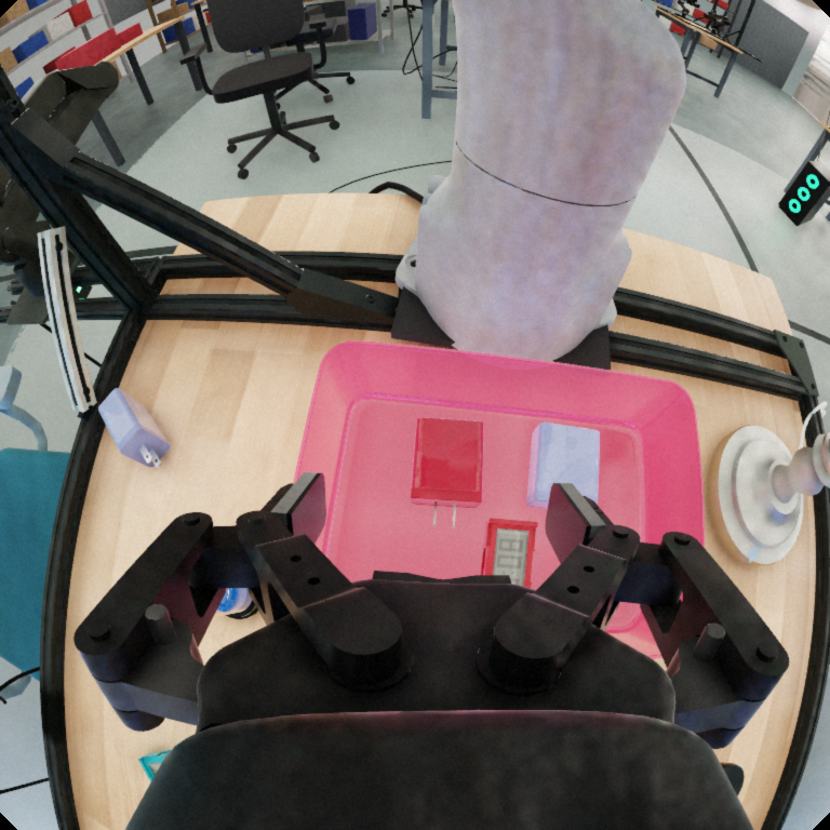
nearer to end effector the lavender plug adapter at column 130, row 429 vs the red plug adapter at column 457, row 459 ... the red plug adapter
sideways offset of the white table lamp at column 759, row 512 from fingertips ... 27.5 centimetres right
Vertical fingertip aim correction toward the white table lamp at column 759, row 512 (wrist cam) ... down
